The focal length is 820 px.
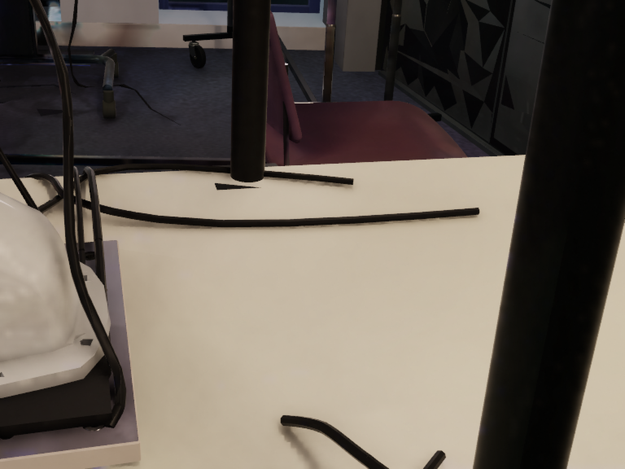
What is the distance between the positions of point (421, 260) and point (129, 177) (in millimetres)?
309

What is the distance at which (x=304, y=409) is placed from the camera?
0.517 metres

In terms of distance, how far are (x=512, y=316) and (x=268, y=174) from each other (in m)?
0.574

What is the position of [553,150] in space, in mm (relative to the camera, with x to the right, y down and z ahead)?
(72, -25, 245)

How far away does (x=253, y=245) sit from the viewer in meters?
0.706

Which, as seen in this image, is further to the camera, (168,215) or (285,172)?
(285,172)

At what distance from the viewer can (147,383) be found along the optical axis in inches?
20.92

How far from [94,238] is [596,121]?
1.537 feet

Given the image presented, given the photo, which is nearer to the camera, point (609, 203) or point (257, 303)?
point (609, 203)

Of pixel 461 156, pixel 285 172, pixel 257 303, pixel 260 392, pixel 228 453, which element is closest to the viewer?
pixel 228 453

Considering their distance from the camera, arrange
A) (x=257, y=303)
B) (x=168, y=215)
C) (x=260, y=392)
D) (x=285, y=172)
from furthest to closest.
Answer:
1. (x=285, y=172)
2. (x=168, y=215)
3. (x=257, y=303)
4. (x=260, y=392)

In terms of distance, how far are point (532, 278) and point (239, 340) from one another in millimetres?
344

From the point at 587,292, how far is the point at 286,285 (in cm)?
40.6

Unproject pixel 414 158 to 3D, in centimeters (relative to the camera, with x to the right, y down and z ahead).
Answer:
(21.7, -16.1, 174.0)

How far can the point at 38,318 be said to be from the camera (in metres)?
0.490

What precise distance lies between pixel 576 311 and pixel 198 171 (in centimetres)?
61.9

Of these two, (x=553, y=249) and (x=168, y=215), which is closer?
(x=553, y=249)

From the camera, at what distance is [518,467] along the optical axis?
292mm

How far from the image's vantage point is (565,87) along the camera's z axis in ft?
0.774

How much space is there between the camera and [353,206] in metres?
0.787

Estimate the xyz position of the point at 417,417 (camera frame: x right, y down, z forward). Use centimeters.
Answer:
(6.6, 11.5, 51.7)

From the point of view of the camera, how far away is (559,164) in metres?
0.244

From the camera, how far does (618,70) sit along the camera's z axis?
0.227 m
